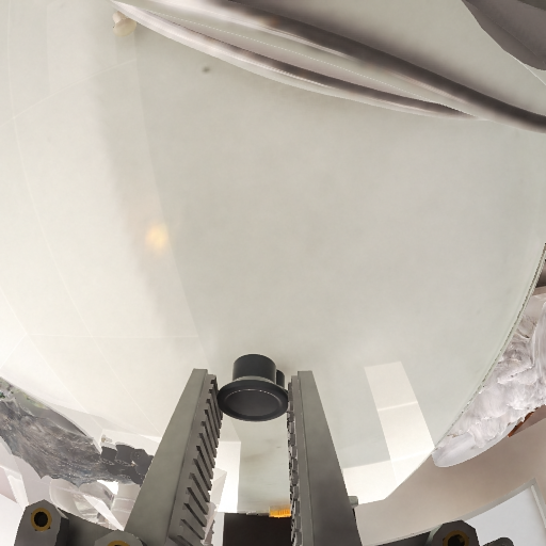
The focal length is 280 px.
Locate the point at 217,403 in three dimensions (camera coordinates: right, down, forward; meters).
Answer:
(-0.018, 0.043, 0.083)

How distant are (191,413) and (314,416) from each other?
0.110 ft

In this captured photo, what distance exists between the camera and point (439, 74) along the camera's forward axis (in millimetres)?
21

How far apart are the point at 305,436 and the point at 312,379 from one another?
2.2 cm

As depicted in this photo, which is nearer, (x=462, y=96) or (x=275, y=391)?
(x=462, y=96)

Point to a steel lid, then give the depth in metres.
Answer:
(221, 14), 0.018 metres

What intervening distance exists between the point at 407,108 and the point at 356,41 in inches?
1.10

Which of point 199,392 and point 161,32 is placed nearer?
point 161,32

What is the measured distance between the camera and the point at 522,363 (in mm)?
193

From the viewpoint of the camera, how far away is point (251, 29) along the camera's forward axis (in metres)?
0.020

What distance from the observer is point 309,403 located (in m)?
0.072

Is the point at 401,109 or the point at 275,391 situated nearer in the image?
the point at 401,109

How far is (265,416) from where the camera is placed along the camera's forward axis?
0.295 feet

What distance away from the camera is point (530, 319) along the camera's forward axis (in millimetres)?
204

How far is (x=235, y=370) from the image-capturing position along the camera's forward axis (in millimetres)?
93

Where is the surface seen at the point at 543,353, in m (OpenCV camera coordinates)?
(0.308, 0.092, 0.201)

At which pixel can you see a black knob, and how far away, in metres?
(255, 398), 0.084 metres

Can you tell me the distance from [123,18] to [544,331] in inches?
17.08

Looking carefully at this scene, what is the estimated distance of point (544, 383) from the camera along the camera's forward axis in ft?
0.602

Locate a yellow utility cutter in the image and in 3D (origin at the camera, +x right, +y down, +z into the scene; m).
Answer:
[285, 508], at (0.017, 0.334, 0.297)
